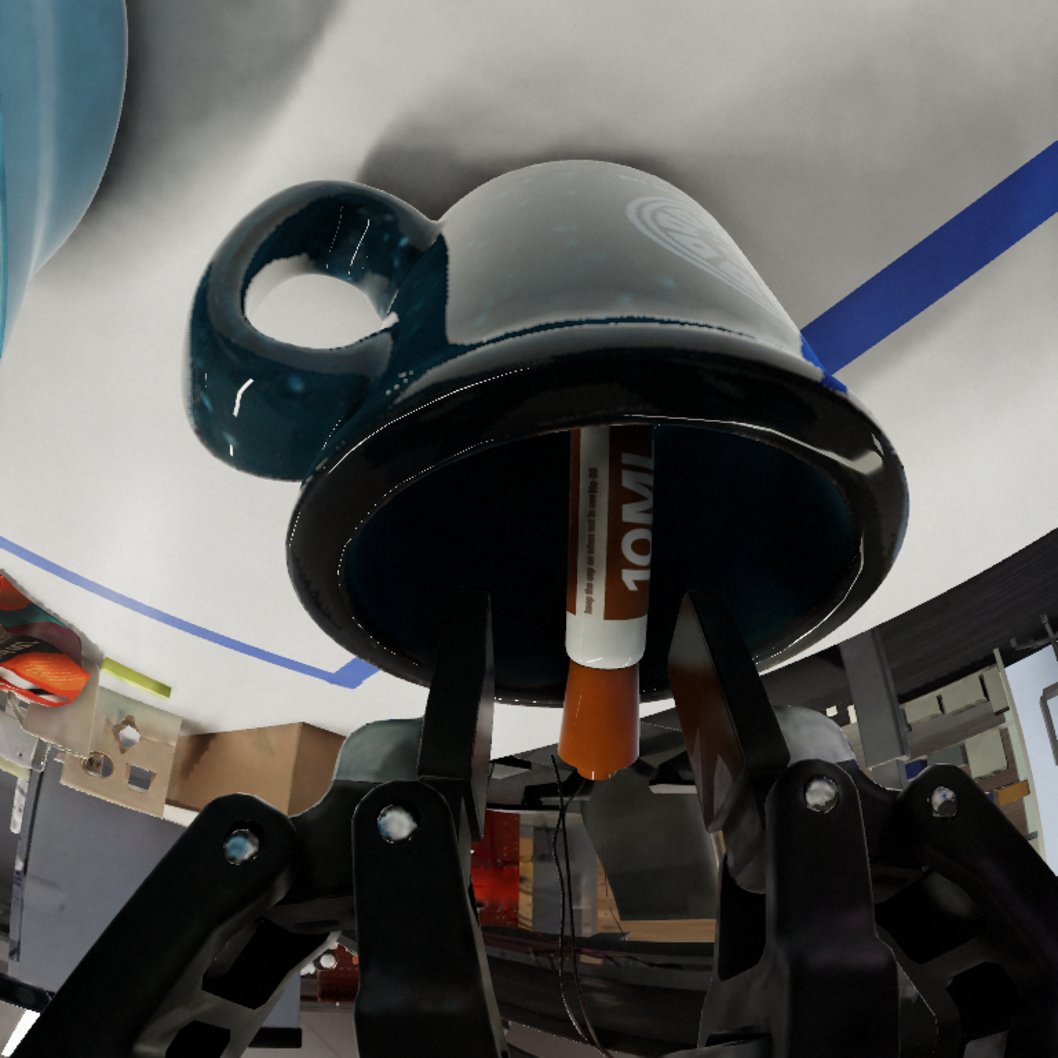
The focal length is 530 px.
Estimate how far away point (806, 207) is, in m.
0.107
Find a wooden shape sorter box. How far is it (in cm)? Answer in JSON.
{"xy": [159, 747], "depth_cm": 52.0}
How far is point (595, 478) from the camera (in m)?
0.100
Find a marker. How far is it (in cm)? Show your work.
Position in the image: (595, 599)
Opposite edges: (567, 544), (651, 546)
Span in the image = sqrt((651 - 567)**2 + (546 - 544)**2) = 84 px
Real span ~ 1.7 cm
Distance = focal length * real span / span in the image = 530 * 1.7 / 84 = 10.7 cm
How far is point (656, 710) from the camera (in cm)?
43.5
